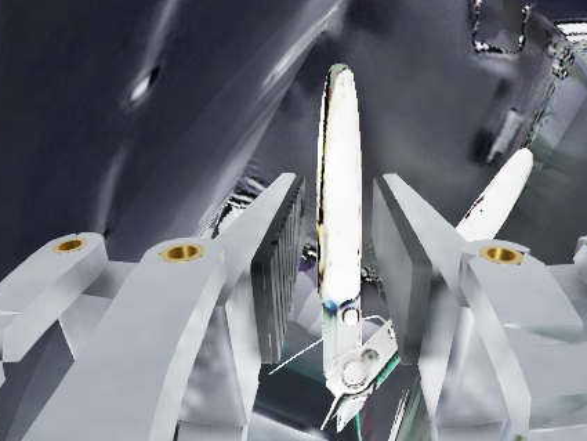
Seen from the camera, which is farther off, the spot at column 252, row 149 or the white handled cutter near column 337, row 177? Answer: The spot at column 252, row 149.
Estimate depth: the spot at column 369, row 100. Answer: 0.119 m.
Would the spot at column 296, row 324 be farther from the viewpoint than the spot at column 176, row 226? Yes or no? Answer: Yes.
Estimate the distance between the camera and the spot at column 325, row 169. Answer: 0.110 m.
Range to the spot at column 457, row 125? Answer: 0.116 m.
depth of the spot at column 165, row 114 Answer: 0.066 m.
